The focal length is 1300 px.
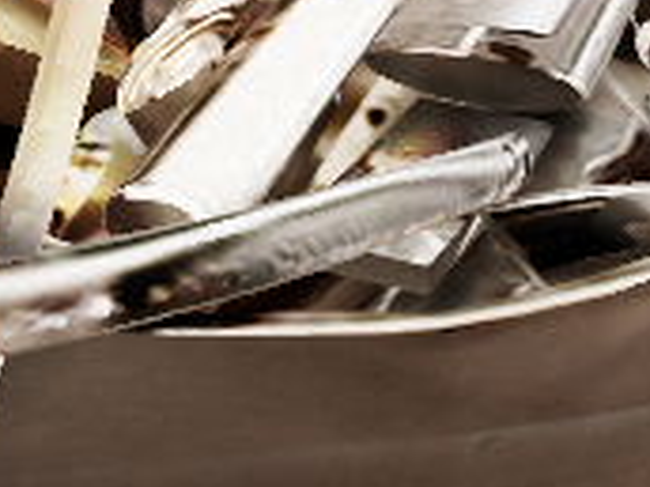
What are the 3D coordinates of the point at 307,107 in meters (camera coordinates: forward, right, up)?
(0.277, -0.003, 0.029)

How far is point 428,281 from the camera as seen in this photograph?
0.269 meters

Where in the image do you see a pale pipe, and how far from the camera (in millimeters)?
(307,66), 280 millimeters

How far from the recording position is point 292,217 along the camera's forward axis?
20.3 centimetres

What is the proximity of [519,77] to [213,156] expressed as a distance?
0.241 ft

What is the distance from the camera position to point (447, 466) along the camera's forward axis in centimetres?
26.4

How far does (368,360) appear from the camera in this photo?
0.200 m

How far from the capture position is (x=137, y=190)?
0.814ft

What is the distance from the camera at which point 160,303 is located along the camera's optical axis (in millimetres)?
187

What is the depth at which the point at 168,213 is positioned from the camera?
24.8 cm

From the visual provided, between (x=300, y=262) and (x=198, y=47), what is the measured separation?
108 mm

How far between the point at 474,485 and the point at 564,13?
111 mm

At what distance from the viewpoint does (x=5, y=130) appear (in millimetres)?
347

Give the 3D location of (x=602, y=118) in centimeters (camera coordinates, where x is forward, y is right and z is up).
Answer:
(29.9, 6.5, 2.9)

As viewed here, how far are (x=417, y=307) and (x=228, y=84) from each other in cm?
6.2
